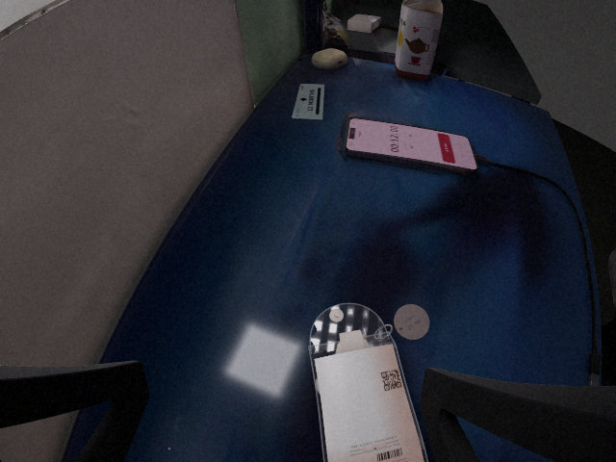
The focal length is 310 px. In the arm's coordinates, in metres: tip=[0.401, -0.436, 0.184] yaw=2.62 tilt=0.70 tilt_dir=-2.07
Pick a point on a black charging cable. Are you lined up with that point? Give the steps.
Black charging cable: at (593, 378)
Where the gripper would land if it went straight down: (298, 407)
Error right in the picture ≈ 0.271 m
Error up in the picture ≈ -0.022 m, after correcting for the viewing angle (in raw pixels, the point is above the landing spot)
Picture right, in the arm's axes = (cos(yaw), sin(yaw)) = (cos(2.62), sin(2.62)) = (-0.867, 0.498)
Picture up, in the arm's axes = (-sin(yaw), cos(yaw)) = (-0.498, -0.867)
Move = error right * picture right + error up * picture up = 0.271 * (-0.867, 0.498) + (-0.022) * (-0.498, -0.867) = (-0.224, 0.154) m
Target = tip + move = (0.401, -0.436) + (-0.224, 0.154) = (0.177, -0.282) m
Distance to move = sqrt((-0.224)^2 + 0.154^2) = 0.272 m
Lined up (within 0.02 m)? 0.272 >= 0.02, so no
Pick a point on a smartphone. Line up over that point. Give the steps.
Smartphone: at (412, 139)
Where the gripper would land if it went straight down: (298, 407)
Error right in the picture ≈ 0.132 m
Error up in the picture ≈ 0.276 m
Picture right, in the arm's axes = (cos(yaw), sin(yaw)) = (cos(2.62), sin(2.62)) = (-0.867, 0.498)
Picture up, in the arm's axes = (-sin(yaw), cos(yaw)) = (-0.498, -0.867)
Move = error right * picture right + error up * picture up = 0.132 * (-0.867, 0.498) + 0.276 * (-0.498, -0.867) = (-0.252, -0.174) m
Target = tip + move = (0.401, -0.436) + (-0.252, -0.174) = (0.149, -0.610) m
Distance to move = sqrt((-0.252)^2 + (-0.174)^2) = 0.306 m
Lined up before moving (within 0.02 m)? 0.306 >= 0.02, so no
